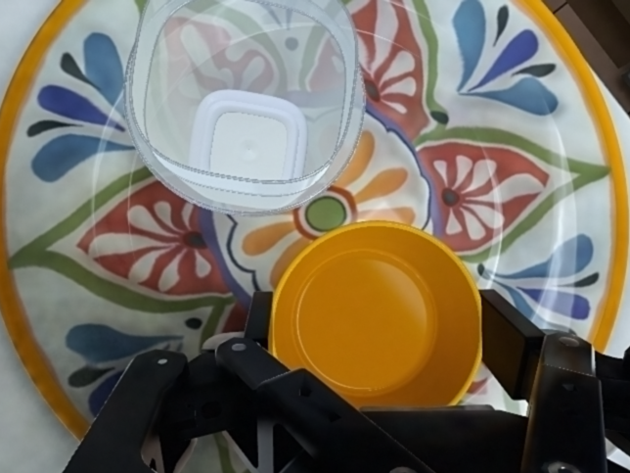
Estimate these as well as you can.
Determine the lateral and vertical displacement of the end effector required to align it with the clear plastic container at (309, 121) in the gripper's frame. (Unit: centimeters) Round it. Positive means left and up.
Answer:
(2, 6)
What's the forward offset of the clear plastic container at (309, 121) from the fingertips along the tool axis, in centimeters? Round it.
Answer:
4
